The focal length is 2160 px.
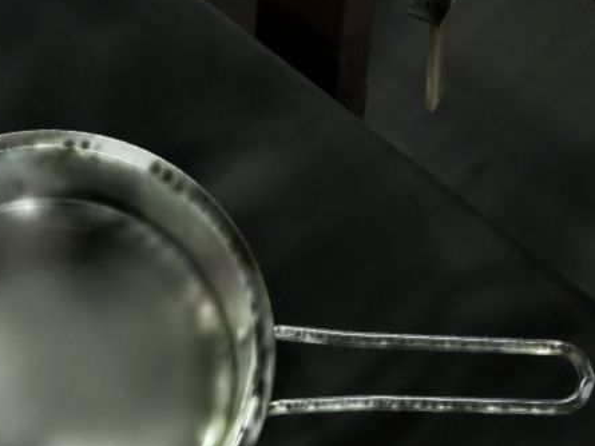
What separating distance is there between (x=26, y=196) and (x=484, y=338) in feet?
0.431

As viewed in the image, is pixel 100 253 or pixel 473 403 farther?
pixel 100 253

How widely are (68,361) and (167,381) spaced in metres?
0.027

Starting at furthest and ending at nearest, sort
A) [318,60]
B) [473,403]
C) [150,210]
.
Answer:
[318,60] → [150,210] → [473,403]

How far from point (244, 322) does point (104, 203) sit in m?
0.055

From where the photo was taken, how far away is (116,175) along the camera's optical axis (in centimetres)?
57.6

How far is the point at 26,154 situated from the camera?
57.2 cm

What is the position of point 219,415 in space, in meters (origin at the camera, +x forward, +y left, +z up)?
(0.568, 0.020, -0.051)

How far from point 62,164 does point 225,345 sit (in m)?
0.065

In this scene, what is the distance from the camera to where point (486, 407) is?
21.43 inches

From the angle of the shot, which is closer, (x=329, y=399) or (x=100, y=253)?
(x=329, y=399)

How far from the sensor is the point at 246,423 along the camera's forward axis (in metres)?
0.542

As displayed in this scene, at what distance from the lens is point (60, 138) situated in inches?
22.48

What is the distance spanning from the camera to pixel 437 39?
1.271 metres

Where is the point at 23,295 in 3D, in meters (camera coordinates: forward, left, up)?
(0.579, 0.074, -0.020)

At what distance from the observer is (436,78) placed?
1.314m

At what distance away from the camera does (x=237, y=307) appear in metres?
0.565

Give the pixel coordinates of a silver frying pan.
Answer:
[52, 342]
